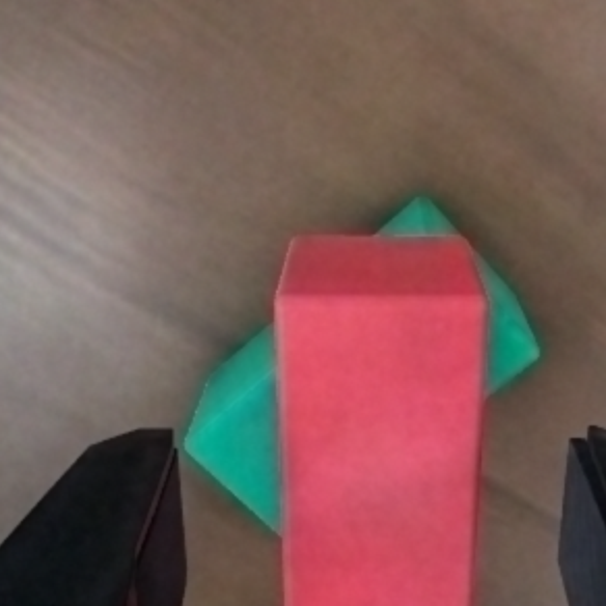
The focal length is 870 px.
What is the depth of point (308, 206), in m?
0.173
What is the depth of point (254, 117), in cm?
16.7
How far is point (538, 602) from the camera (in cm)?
20.6
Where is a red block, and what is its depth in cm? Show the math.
Pixel: (401, 534)
Endpoints: (278, 446), (481, 446)
Size in pixels = 481 - 278 = 203 px
Actual size ≈ 2.9 cm
Distance = focal length · actual size / size in pixels = 870 · 2.9 / 203 = 12.4 cm
